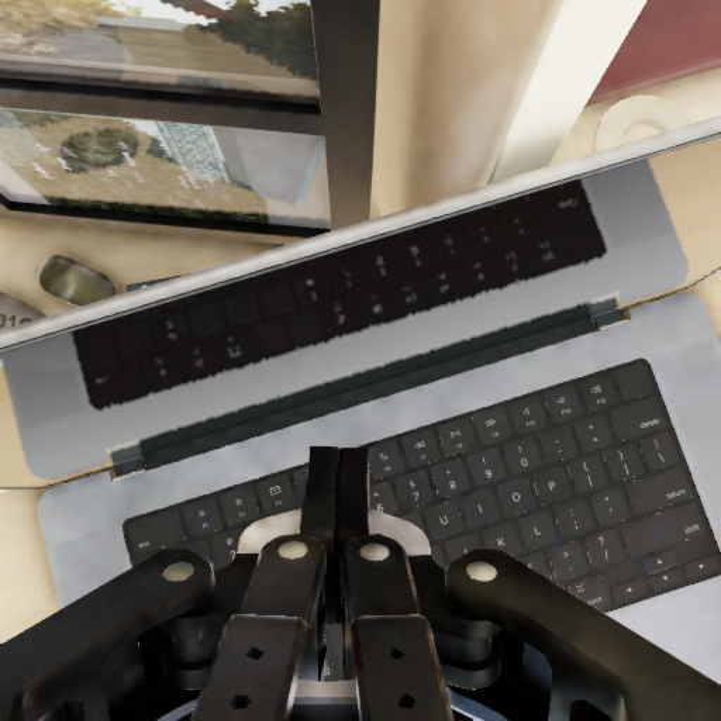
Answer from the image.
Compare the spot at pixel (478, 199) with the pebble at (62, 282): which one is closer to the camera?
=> spot at pixel (478, 199)
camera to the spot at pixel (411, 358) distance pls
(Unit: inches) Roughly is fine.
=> 14
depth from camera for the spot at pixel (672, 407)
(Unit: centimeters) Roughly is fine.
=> 40
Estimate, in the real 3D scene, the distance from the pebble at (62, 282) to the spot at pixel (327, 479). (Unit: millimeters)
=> 281
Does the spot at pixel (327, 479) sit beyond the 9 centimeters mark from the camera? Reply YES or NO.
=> YES.
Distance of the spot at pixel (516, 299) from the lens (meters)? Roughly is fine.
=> 0.29
